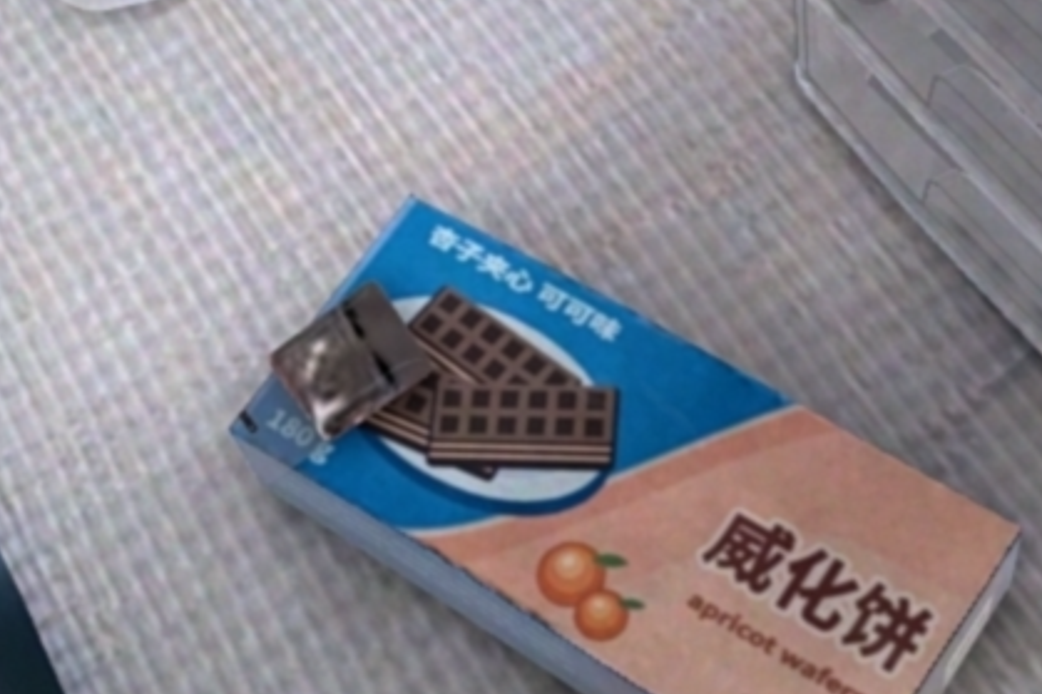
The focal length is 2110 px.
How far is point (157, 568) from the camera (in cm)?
66.3
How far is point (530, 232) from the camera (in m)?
0.705
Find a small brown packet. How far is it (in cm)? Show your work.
Pixel: (334, 349)
Endpoints: (238, 440), (404, 323)
Span in pixels = √((404 − 238)² + (440 − 323)²) = 203 px
Real span ≈ 6.1 cm
Depth = focal length × real span ÷ span in pixels = 2110 × 6.1 ÷ 203 = 63.4 cm
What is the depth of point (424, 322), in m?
0.644
